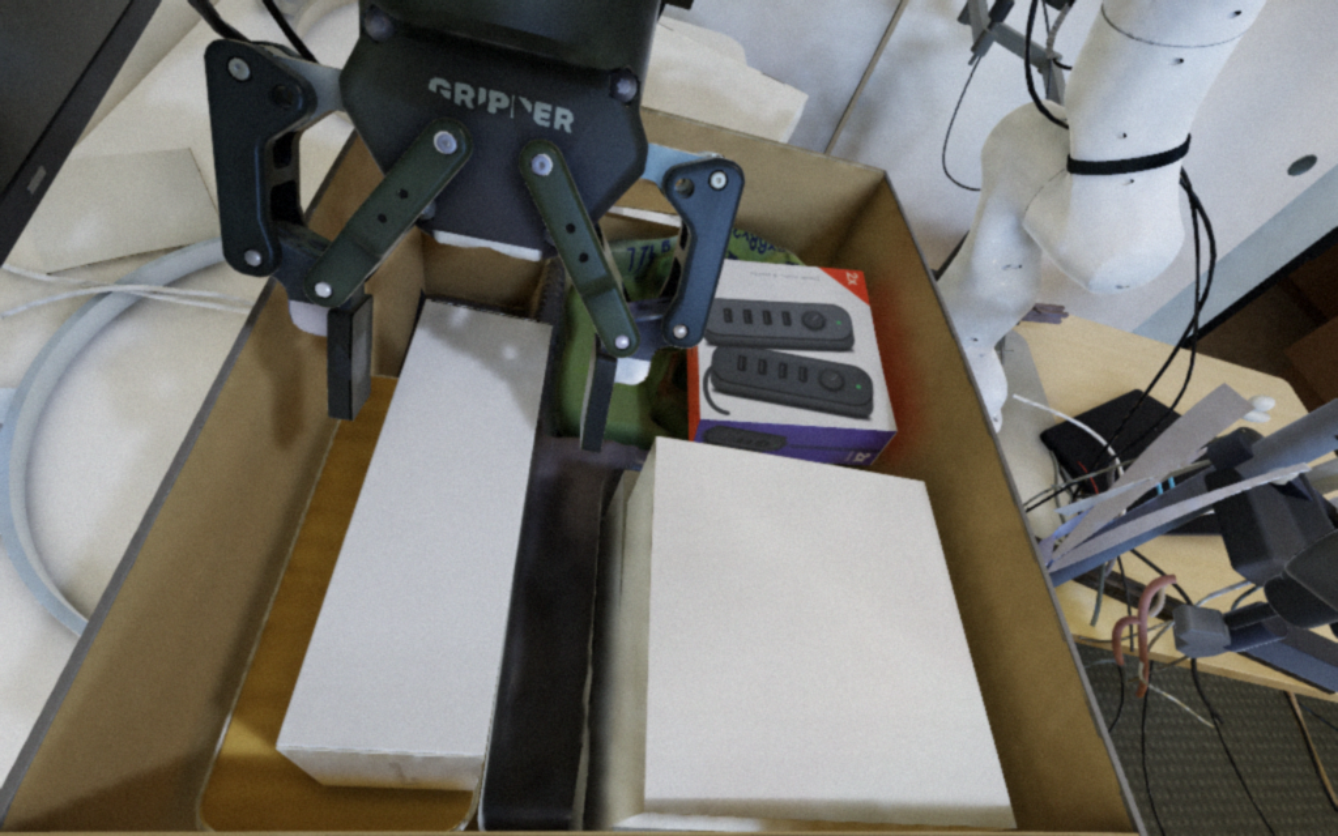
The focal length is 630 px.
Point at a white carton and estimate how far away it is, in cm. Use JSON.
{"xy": [416, 683], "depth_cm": 18.2}
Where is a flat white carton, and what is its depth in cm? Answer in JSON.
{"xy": [744, 685], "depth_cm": 23.0}
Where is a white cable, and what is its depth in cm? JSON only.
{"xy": [145, 288], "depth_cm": 48.4}
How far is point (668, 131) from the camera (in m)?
0.402
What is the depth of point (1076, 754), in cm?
22.5
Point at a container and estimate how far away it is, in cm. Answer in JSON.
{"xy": [197, 803], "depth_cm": 21.4}
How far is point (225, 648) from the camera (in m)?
0.239
